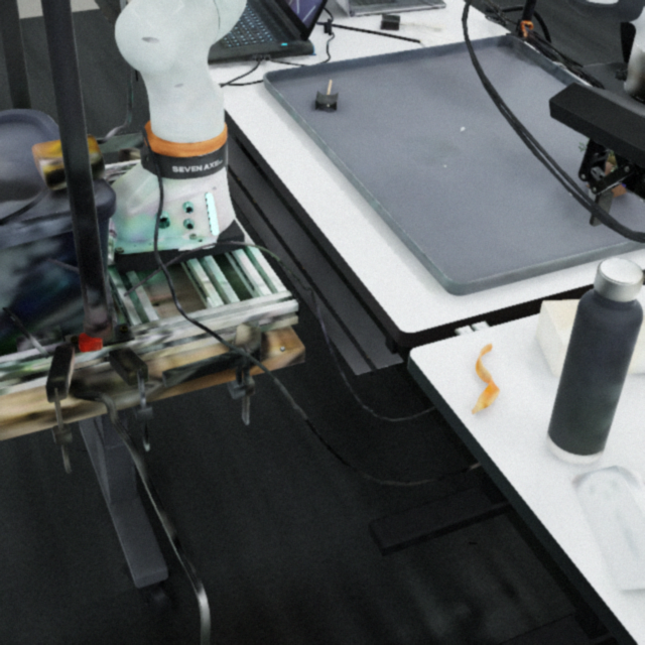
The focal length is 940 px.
Query: Where along the depth axis is the black bottle at (x=599, y=368), counting from the camera?
Result: Somewhere near 1.06 meters.
Query: Has the spot at pixel (x=616, y=391) got more than 0.55 meters of space between it and the camera?
Result: Yes.
Query: Who's closer to the camera, the spot at pixel (x=15, y=426) or the spot at pixel (x=274, y=624)?
Result: I'd say the spot at pixel (x=15, y=426).
Query: Estimate depth: the spot at pixel (x=502, y=121).
Result: Its depth is about 1.85 meters.
